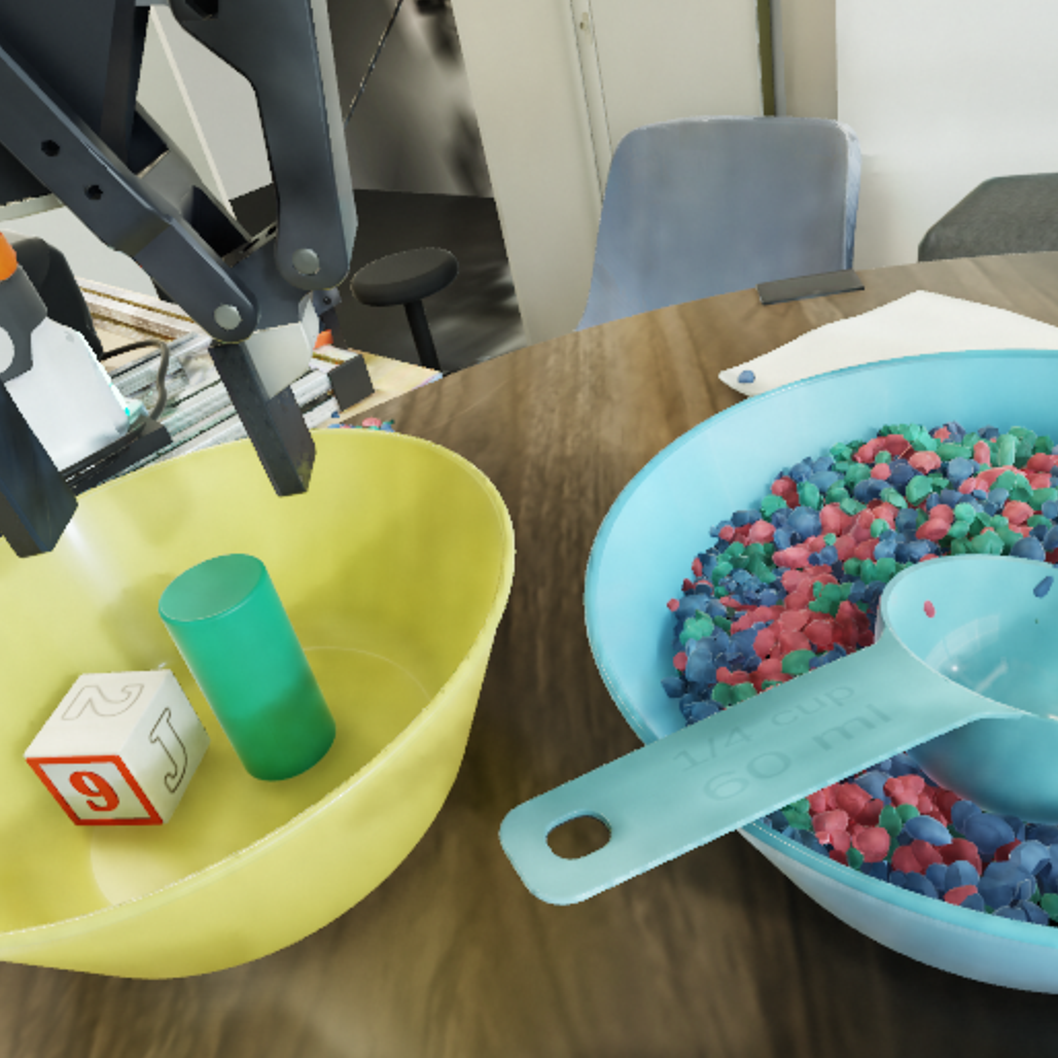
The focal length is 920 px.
The green block near [248, 674] has a width of 1.1 inches.
The estimated depth of the green block near [248, 674] from the camera is 9.2 inches.
The real-world length of the green block near [248, 674] comes to approximately 2.5 inches.
From where the picture was taken, the white block near [101, 731] is about 9.5 inches away.
